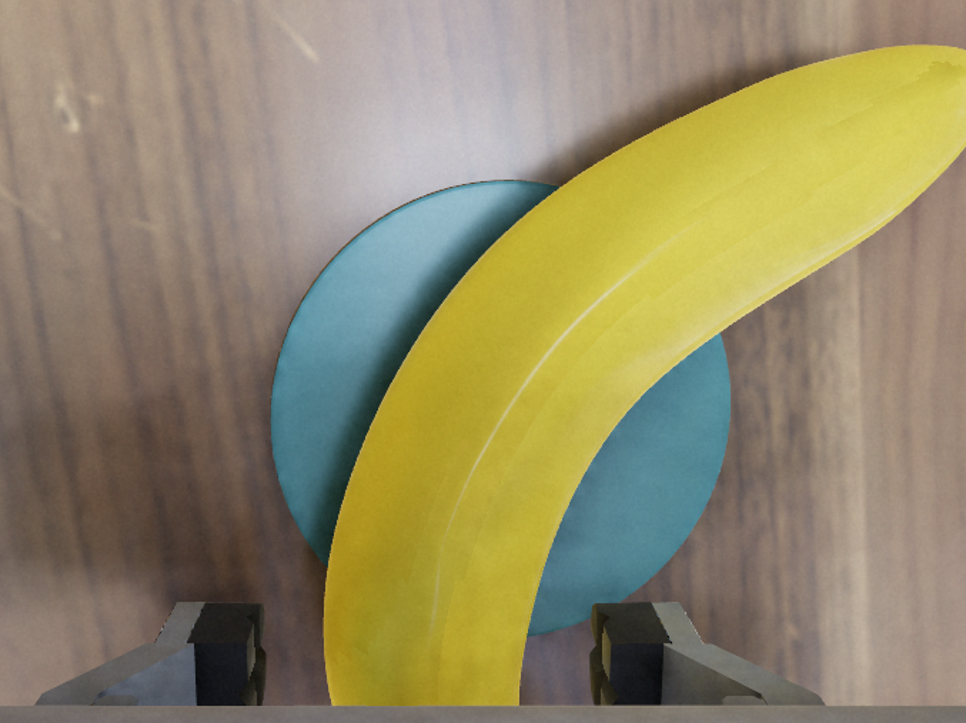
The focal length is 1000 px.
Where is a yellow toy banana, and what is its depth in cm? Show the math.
Location: (842, 153)
Opposite edges: (329, 692), (837, 57)
Size in pixels = √((837 - 329)² + (692 - 57)²) = 813 px
True size ≈ 13.1 cm
Distance = focal length · true size / size in pixels = 1000 · 13.1 / 813 = 16.1 cm
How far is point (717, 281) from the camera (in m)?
0.152
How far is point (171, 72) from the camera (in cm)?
17.5
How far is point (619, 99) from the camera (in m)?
0.185
